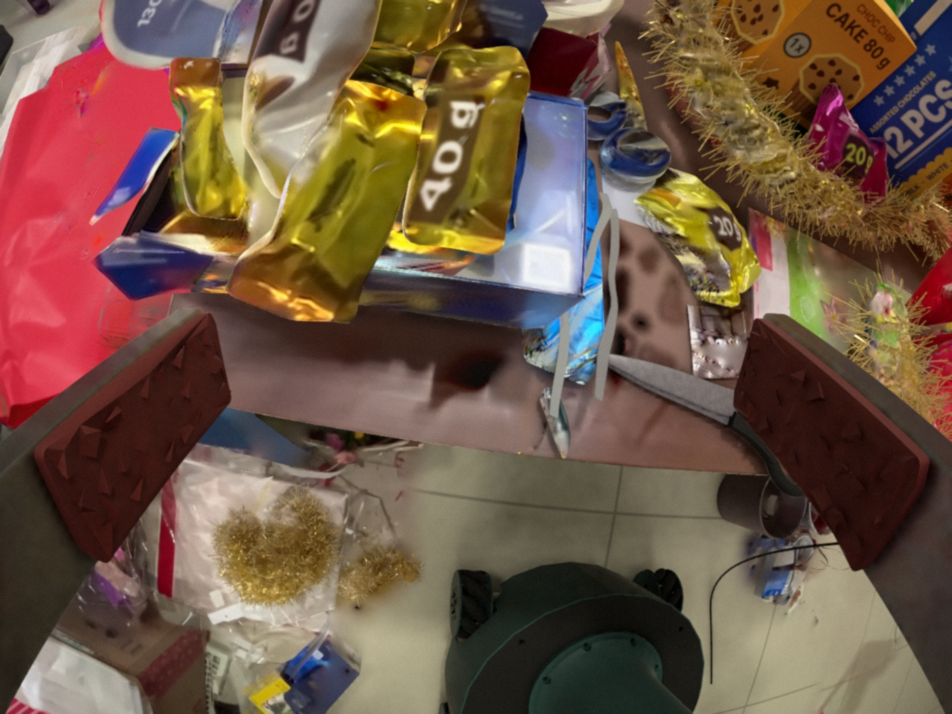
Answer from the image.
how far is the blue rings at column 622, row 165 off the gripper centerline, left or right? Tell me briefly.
It comes to 8 cm to the right.
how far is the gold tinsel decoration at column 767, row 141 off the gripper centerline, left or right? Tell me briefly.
It comes to 15 cm to the right.
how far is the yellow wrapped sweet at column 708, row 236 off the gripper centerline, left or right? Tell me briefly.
It comes to 12 cm to the right.
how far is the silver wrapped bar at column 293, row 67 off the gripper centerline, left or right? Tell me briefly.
It comes to 6 cm to the left.
